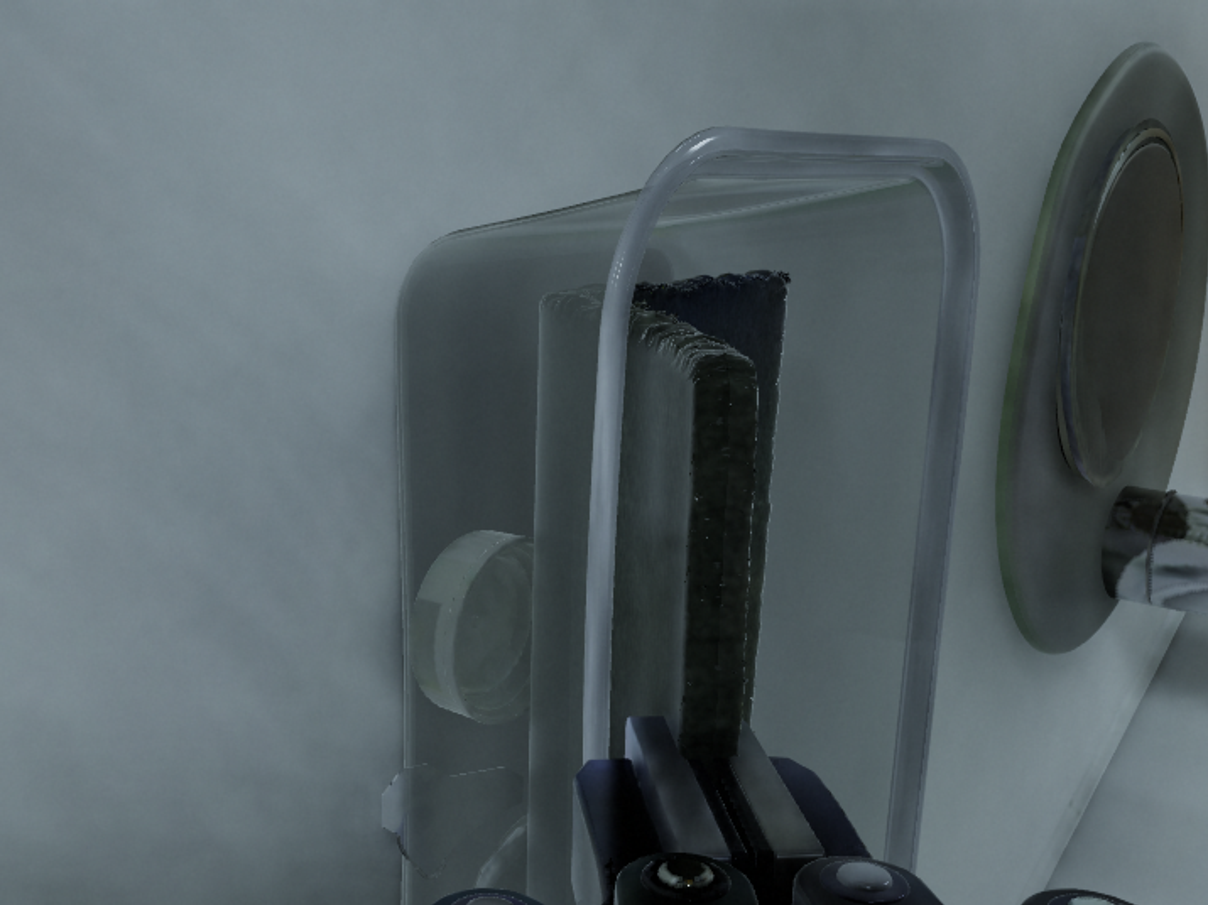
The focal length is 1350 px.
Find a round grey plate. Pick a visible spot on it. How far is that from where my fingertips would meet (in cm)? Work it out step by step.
Where the fingertips would meet: pixel (677, 791), depth ~ 16.6 cm
Round grey plate: pixel (1151, 255), depth ~ 48.0 cm
Ahead = object depth - fingertip depth = 48.0 - 16.6 = 31.4 cm
Right of the fingertips ~ 22.8 cm
Down from the fingertips ~ -13.2 cm
Straight-line distance = sqrt(ahead**2 + right**2 + down**2) = sqrt(31.4**2 + 22.8**2 + (-13.2)**2) = 41.0 cm
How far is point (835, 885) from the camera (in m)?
0.119
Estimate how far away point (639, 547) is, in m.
0.171
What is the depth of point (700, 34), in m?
0.259
